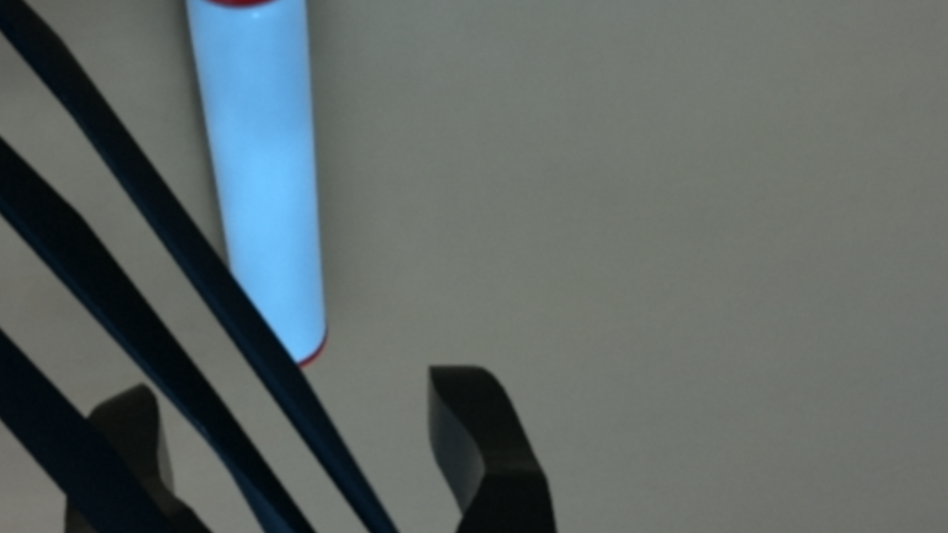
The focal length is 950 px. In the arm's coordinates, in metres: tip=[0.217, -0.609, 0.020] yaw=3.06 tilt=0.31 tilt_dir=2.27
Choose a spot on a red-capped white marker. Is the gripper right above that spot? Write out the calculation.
Red-capped white marker: pixel (284, 254)
Spot straight below the gripper: (278, 165)
Error right in the picture ≈ 0.000 m
Error up in the picture ≈ -0.024 m
Picture right, in the arm's axes = (cos(yaw), sin(yaw)) = (cos(3.06), sin(3.06)) = (-0.997, 0.082)
Picture up, in the arm's axes = (-sin(yaw), cos(yaw)) = (-0.082, -0.997)
Move = error right × picture right + error up × picture up = 0.000 × (-0.997, 0.082) + (-0.024) × (-0.082, -0.997) = (0.002, 0.024) m
New position = tip + move = (0.217, -0.609) + (0.002, 0.024) = (0.219, -0.585) m
Distance to move = √(0.002² + 0.024²) = 0.024 m
Lined up (within 0.02 m)? 0.024 ≥ 0.02, so no
